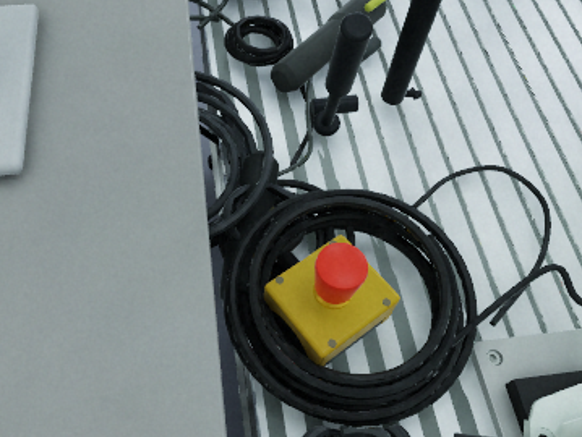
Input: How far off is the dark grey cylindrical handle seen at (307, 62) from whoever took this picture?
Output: 0.58 metres.
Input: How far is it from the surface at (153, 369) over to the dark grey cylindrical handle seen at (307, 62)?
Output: 0.37 metres.
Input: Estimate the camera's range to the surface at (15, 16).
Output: 0.49 metres.
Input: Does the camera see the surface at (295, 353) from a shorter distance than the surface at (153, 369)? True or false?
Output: False.
